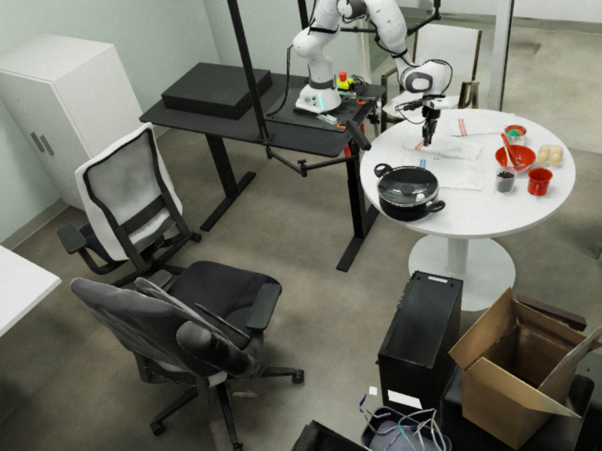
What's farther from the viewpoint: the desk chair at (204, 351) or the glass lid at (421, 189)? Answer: The glass lid
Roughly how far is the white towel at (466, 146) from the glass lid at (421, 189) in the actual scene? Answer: 45 cm
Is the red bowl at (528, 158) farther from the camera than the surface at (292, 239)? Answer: Nope
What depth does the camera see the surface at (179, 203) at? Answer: 276 cm
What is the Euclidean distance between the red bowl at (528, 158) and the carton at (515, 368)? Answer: 100 cm
